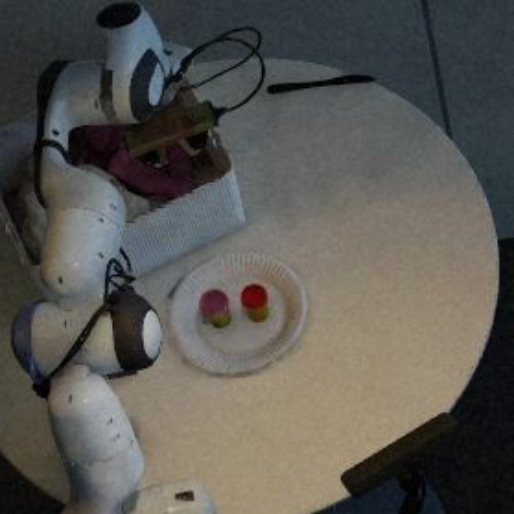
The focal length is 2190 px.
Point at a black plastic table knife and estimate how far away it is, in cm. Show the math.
Location: (286, 87)
Endpoints: (267, 89), (373, 77)
Apparent size = √((373 - 267)² + (89 - 77)²) = 107 px
Real size ≈ 18.3 cm
Distance from the camera = focal length × real size / apparent size = 2190 × 18.3 / 107 = 374.6 cm
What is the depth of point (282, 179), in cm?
370.1
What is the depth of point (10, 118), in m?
4.392
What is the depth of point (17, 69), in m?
4.251
